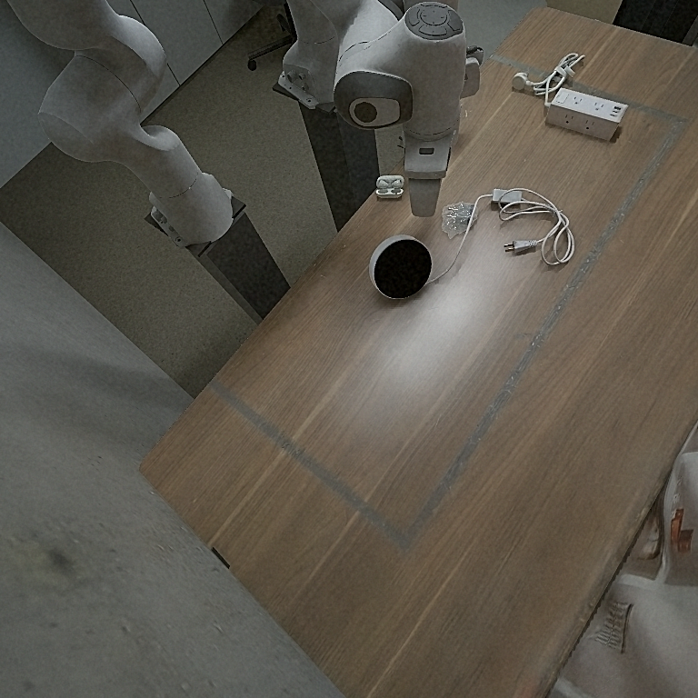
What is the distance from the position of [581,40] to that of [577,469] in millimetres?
1023

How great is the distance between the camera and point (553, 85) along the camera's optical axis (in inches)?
37.00

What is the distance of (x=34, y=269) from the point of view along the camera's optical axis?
1813 millimetres

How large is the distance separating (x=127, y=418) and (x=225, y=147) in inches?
73.26

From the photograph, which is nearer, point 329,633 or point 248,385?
point 329,633

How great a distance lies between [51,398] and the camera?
2.566 feet

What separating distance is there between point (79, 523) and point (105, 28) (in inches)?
26.35

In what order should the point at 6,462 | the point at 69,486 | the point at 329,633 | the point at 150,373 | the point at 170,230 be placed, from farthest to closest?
1. the point at 150,373
2. the point at 170,230
3. the point at 329,633
4. the point at 69,486
5. the point at 6,462

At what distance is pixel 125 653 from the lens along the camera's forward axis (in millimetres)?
399

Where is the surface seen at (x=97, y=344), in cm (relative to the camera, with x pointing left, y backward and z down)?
(88.8, -140.9, -1.4)

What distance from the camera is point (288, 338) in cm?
82.1

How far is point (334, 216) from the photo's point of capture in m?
1.53

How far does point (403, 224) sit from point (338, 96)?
36.0cm

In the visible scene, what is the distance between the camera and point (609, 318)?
0.73 meters

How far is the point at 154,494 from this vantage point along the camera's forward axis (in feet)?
2.40

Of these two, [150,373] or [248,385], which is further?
[150,373]

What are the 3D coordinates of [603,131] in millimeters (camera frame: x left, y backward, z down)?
(-541, -850, -464)
